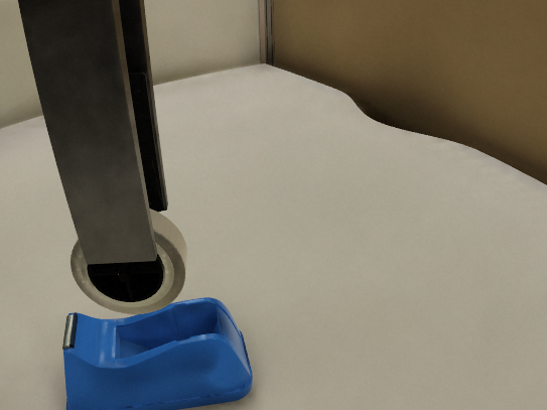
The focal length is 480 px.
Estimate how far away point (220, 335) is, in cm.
24.4
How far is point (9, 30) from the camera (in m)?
0.58
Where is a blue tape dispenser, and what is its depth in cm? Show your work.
Pixel: (169, 376)
Opposite edges: (64, 368), (245, 347)
Size in the image = sqrt((245 - 64)**2 + (368 - 347)**2) = 182 px
Actual size ~ 10.0 cm
Depth = focal length * actual size / size in the image = 480 * 10.0 / 182 = 26.4 cm
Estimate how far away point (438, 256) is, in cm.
35.4
